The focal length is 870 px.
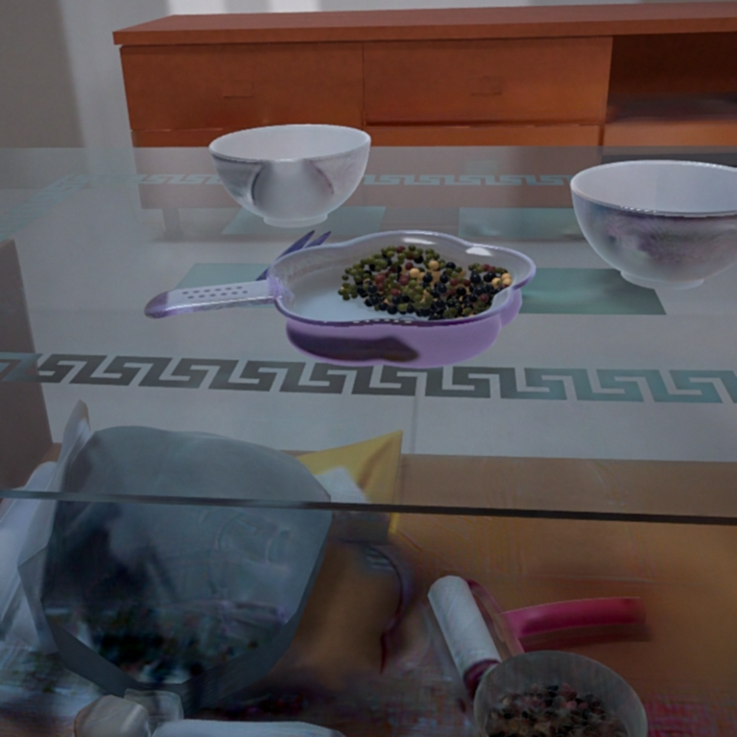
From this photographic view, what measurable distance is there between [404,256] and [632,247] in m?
0.131

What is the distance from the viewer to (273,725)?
0.618 metres

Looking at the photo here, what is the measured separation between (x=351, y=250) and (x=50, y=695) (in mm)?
432

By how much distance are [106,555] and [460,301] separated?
36.9 centimetres

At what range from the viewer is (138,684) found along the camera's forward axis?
64.6 centimetres

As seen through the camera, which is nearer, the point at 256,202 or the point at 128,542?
the point at 256,202

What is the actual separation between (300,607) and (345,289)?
0.341 meters

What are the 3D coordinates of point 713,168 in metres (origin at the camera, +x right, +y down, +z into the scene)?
(0.221, -0.128, 0.560)

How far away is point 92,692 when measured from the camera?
684 mm

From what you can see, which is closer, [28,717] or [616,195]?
[616,195]

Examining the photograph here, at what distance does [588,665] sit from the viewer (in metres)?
0.645

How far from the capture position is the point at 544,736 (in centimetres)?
60.6

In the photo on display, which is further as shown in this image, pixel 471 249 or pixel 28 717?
pixel 28 717

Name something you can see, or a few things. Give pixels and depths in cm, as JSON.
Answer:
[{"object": "seeds", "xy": [546, 718], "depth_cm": 62.0}, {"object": "mixed beans", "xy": [425, 304], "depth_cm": 47.9}, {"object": "white cylinder", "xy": [468, 641], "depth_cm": 67.8}, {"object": "flower shaped dish", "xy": [350, 324], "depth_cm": 41.6}, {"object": "white bowl", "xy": [695, 238], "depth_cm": 47.8}]

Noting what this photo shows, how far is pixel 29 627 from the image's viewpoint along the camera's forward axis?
74.4 centimetres

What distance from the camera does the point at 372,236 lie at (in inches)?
21.22

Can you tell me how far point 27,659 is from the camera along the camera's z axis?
0.709 m

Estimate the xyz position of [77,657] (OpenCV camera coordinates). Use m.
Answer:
(-0.227, 0.226, 0.682)
